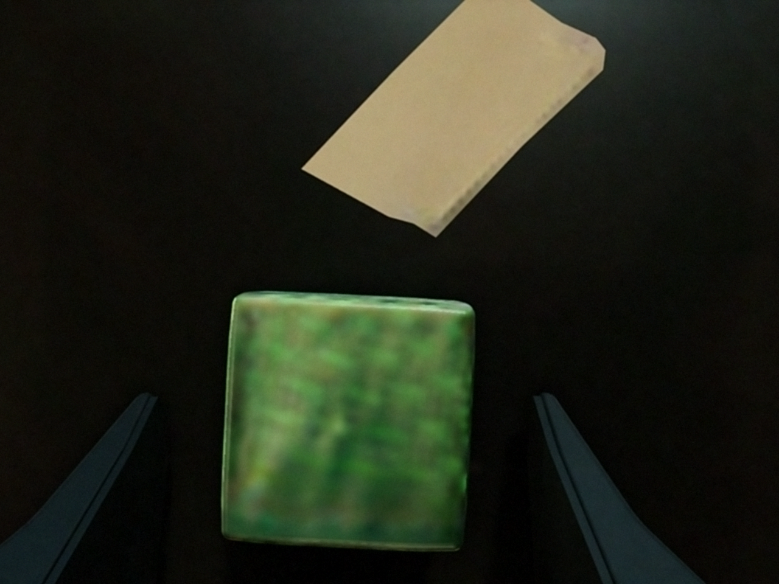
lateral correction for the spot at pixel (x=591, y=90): right
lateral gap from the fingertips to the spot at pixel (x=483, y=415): right: 2.0 cm
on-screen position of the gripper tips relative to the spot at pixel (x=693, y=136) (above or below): below
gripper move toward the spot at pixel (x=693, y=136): right: 5.2 cm, up: 3.6 cm and forward: 2.5 cm
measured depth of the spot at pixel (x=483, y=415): 13.1 cm
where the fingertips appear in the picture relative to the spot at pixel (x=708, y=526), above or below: above
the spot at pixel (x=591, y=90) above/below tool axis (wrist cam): up: 4.3 cm
